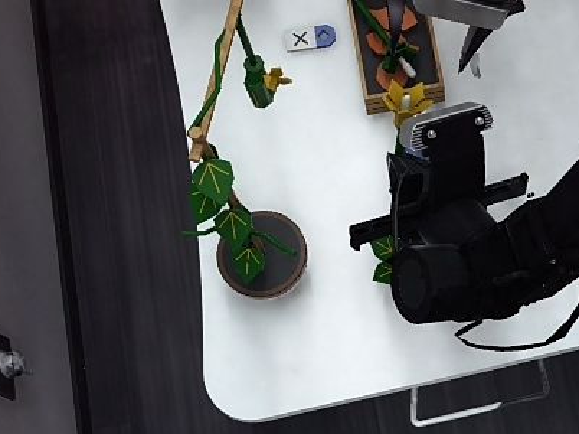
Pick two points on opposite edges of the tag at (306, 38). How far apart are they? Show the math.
Actual span ≈ 5.3 cm
Endpoints: (285, 42), (335, 34)
Span in pixels = √((335 - 285)² + (42 - 34)²) = 51 px
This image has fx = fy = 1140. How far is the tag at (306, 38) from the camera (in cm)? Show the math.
Distance = focal length · actual span / span in pixels = 1140 · 5.3 / 51 = 118.5 cm
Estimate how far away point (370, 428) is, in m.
1.739
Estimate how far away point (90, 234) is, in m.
1.862
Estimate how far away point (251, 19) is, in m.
1.194
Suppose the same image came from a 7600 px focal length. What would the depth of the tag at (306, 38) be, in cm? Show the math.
Distance = focal length · actual span / span in pixels = 7600 · 5.3 / 51 = 789.8 cm
